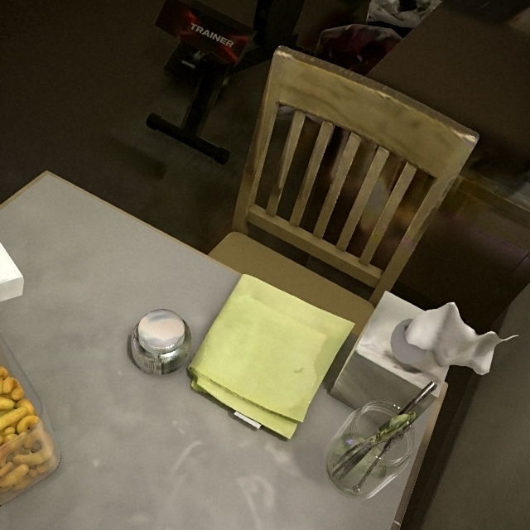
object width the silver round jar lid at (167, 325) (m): 0.06
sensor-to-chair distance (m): 0.96
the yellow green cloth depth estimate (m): 0.73
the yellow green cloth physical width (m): 0.17
